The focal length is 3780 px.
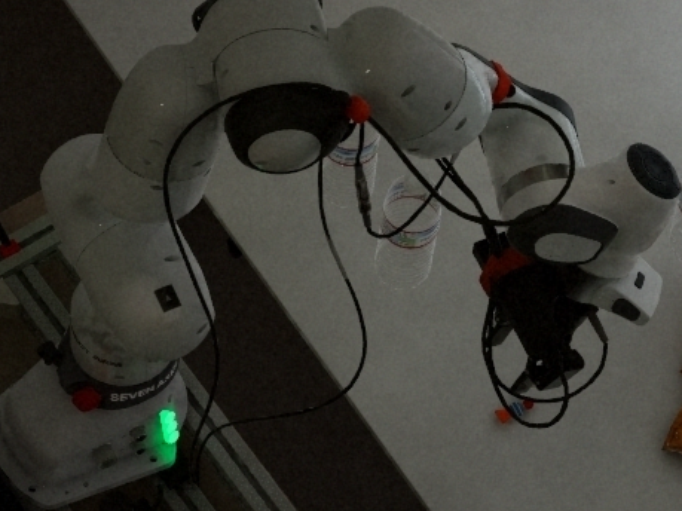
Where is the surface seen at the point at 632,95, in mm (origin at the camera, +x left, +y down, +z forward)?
(-333, -183, 4313)

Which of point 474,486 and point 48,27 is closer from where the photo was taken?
point 474,486

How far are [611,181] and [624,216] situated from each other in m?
0.04

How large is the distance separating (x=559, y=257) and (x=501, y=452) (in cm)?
35.3

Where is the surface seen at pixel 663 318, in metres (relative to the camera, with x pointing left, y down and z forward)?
(-0.356, 0.070, 4.169)

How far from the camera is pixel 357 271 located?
164.59 inches

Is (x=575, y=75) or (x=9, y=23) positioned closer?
(x=575, y=75)

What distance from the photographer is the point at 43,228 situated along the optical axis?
4185 millimetres

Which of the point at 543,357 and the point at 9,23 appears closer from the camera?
the point at 543,357

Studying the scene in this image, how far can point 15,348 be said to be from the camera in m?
4.15

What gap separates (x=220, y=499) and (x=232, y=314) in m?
0.94

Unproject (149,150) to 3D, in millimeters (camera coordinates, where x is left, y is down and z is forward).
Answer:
(181, -99, 3572)

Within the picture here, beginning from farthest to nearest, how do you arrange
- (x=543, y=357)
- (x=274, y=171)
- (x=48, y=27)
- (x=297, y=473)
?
(x=48, y=27) > (x=297, y=473) > (x=543, y=357) > (x=274, y=171)

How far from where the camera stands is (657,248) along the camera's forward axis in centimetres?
421.3

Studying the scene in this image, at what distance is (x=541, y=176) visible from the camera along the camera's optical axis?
3775 mm

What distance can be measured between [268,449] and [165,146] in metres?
1.39

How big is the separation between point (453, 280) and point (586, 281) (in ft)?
1.12

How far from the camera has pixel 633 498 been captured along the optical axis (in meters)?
4.06

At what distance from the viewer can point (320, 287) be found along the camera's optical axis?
4.17 metres

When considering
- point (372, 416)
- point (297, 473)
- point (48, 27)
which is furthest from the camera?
point (48, 27)

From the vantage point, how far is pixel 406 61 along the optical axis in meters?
3.53

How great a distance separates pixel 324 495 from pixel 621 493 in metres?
0.88

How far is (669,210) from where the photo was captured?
12.459 feet
